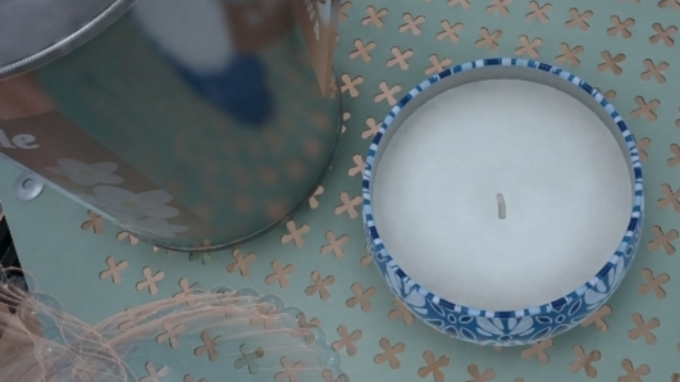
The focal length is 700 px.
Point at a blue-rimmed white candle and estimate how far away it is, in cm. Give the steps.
Location: (533, 187)
Edge pixels: (503, 58), (503, 345)
Size in pixels = 345 - 58 = 287 px
Real size ≈ 6.2 cm
Distance = focal length × real size / size in pixels = 700 × 6.2 / 287 = 15.1 cm
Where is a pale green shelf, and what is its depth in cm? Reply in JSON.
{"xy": [51, 230], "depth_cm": 19.6}
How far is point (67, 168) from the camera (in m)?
0.132
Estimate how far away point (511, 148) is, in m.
0.155
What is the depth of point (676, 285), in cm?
16.8
